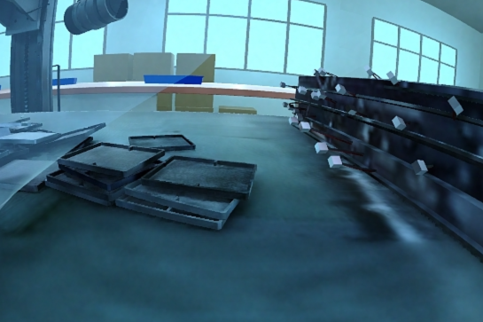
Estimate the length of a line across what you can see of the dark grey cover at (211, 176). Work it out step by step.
Actual size ≈ 3.2 cm
Endpoints: (151, 169), (253, 182)
Apparent size = √((253 - 151)² + (182 - 169)²) = 103 px
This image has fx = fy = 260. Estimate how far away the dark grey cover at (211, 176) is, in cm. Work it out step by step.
Depth = focal length · actual size / apparent size = 260 · 3.2 / 103 = 8.1 cm
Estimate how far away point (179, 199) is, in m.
0.07
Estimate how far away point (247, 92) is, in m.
1.06
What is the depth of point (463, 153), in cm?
6.4
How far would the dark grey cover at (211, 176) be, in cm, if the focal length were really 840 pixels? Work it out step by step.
Depth = focal length · actual size / apparent size = 840 · 3.2 / 103 = 26.1 cm
